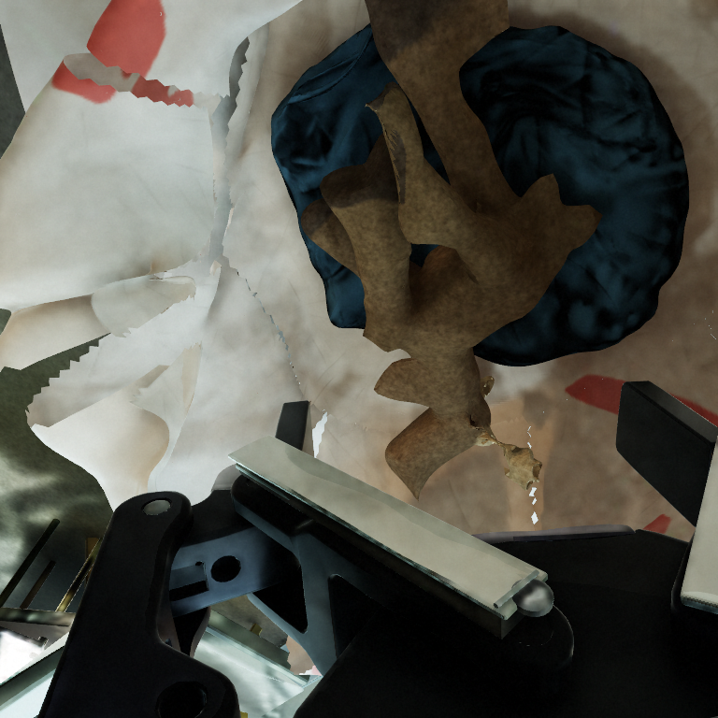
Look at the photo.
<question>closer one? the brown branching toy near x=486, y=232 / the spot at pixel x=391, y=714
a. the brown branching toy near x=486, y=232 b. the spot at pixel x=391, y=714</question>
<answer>b</answer>
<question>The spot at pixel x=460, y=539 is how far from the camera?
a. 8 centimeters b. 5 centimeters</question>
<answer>a</answer>
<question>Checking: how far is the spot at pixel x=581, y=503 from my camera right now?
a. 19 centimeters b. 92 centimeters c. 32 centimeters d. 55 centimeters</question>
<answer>c</answer>
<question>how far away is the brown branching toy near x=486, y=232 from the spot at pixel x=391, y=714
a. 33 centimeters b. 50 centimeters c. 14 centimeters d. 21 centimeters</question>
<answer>d</answer>
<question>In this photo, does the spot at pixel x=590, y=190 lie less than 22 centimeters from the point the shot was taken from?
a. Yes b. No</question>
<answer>b</answer>
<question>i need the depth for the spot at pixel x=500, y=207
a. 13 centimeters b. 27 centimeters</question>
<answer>b</answer>
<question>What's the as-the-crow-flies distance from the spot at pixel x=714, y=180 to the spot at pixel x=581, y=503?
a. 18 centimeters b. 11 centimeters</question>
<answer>a</answer>
